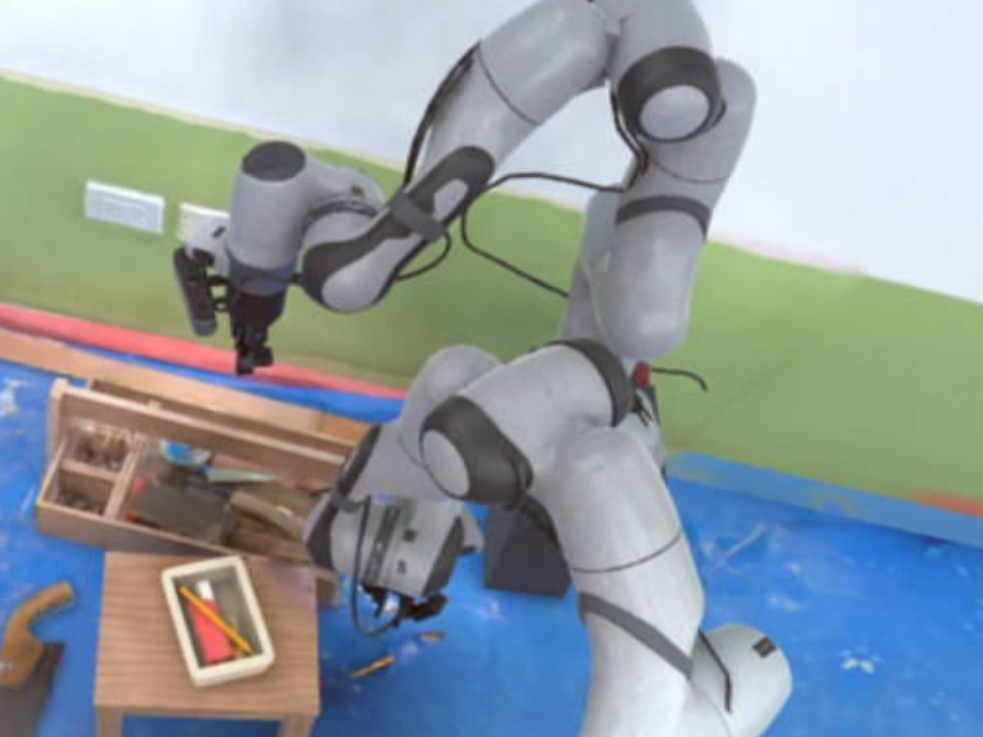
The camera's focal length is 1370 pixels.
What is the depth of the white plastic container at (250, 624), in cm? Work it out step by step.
Physical size ≈ 16.9 cm
Edges: (201, 561), (236, 678)
Apparent size = √((236 − 201)² + (678 − 561)²) = 122 px
Depth = focal length × physical size ÷ apparent size = 1370 × 16.9 ÷ 122 = 189.8 cm
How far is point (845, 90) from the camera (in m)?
1.812
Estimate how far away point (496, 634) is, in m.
2.143
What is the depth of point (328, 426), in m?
2.323
